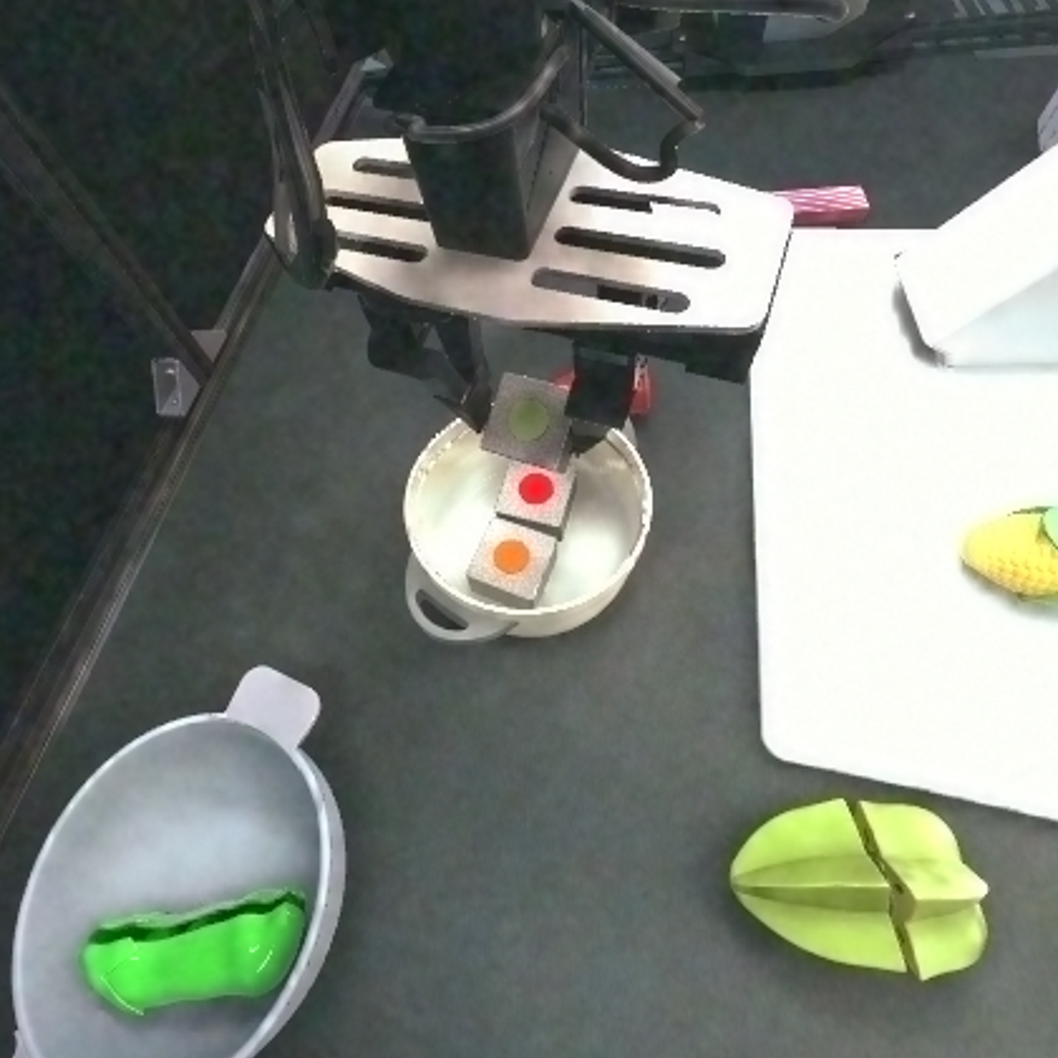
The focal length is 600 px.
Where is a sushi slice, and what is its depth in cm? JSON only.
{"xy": [520, 432], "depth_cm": 25.9}
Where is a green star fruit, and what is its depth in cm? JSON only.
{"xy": [943, 882], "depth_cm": 19.3}
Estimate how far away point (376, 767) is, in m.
0.280
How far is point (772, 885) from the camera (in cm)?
20.9
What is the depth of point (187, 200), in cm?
42.5
